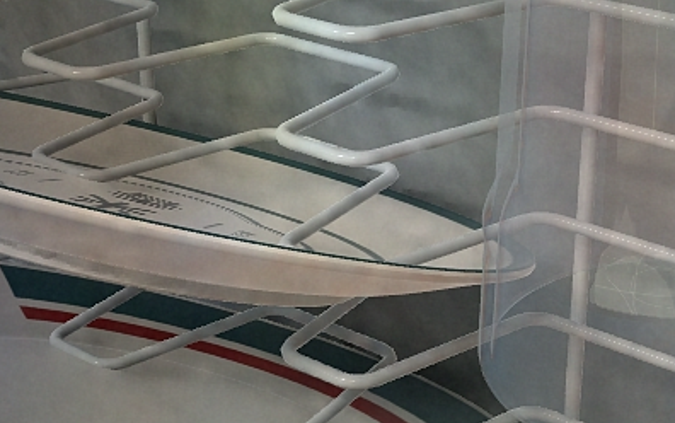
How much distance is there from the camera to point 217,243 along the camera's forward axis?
0.241 metres

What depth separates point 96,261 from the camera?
27.4 cm

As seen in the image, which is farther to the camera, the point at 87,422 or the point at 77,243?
the point at 87,422

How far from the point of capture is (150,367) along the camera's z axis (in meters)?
0.381

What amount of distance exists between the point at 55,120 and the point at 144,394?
8.8 centimetres

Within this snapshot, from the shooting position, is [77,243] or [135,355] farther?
[135,355]

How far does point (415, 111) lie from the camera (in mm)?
380

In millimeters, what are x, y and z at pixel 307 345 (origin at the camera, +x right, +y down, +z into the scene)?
(-9, 39, 423)

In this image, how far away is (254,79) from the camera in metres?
0.418

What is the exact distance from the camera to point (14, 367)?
34.6cm

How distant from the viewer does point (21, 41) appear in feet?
1.605

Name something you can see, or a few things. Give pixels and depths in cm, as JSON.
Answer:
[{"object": "clear cup", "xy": [631, 81], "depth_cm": 21.3}]

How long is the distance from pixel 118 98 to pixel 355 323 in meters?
0.109

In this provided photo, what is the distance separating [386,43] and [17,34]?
161 millimetres

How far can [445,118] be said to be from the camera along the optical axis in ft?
1.227

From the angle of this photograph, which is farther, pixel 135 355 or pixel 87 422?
pixel 135 355

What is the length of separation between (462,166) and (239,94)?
0.081 metres

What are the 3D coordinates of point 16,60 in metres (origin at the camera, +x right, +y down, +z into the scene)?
(-0.106, -0.050, 0.494)
